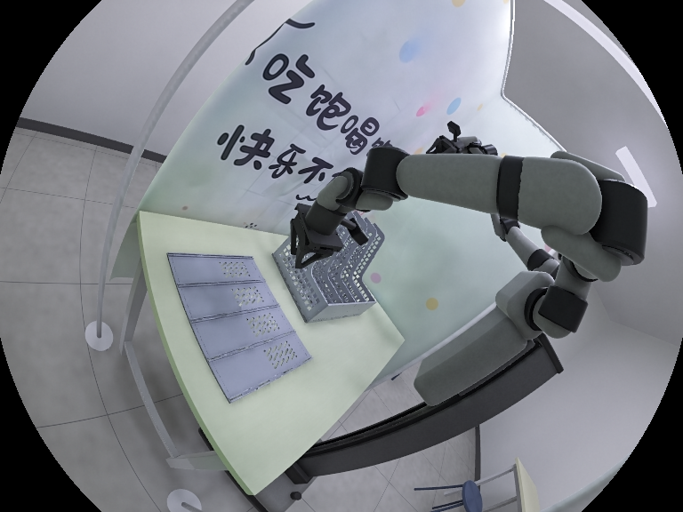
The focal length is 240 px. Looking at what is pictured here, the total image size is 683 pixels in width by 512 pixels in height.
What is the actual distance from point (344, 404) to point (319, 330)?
8.74 inches

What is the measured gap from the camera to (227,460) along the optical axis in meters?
0.240

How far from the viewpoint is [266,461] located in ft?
0.917

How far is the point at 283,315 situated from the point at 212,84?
76.04 inches

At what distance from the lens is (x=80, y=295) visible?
0.614 m

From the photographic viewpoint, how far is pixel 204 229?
22.09 inches

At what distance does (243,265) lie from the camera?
0.595 meters

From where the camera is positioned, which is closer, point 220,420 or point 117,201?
point 220,420

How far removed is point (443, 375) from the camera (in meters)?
0.473

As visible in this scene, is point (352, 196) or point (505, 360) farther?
point (505, 360)

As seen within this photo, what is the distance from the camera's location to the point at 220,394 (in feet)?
1.048

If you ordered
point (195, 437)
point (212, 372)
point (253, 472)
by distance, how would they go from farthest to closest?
point (195, 437), point (212, 372), point (253, 472)

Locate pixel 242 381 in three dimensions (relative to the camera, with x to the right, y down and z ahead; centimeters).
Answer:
(-17.8, 22.5, 36.8)

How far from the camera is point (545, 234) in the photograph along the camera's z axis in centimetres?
15.9

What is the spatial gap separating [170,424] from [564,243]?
4.039 feet

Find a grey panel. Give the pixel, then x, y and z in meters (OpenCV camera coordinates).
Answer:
[198, 290], at (-0.290, 0.070, 0.430)

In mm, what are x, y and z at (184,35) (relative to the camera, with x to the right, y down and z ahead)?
(-1085, -1528, 906)

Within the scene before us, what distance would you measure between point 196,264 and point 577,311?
2.494 ft
